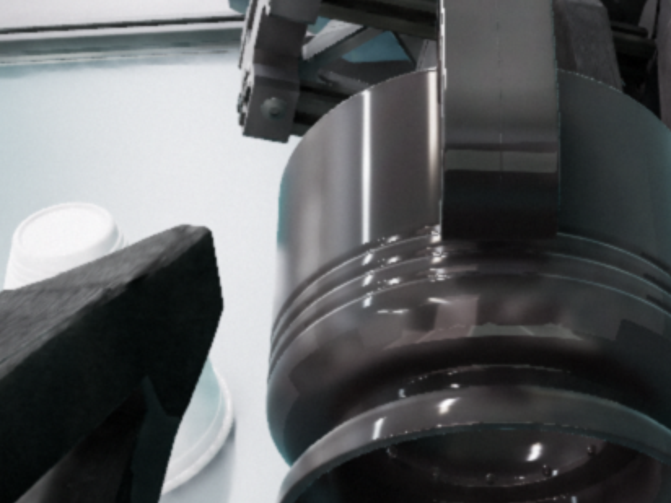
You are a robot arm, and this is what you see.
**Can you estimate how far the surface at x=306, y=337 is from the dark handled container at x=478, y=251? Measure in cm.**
About 2.9 cm

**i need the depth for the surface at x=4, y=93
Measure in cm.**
About 67.6 cm

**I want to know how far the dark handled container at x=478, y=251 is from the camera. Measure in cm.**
About 20.5 cm

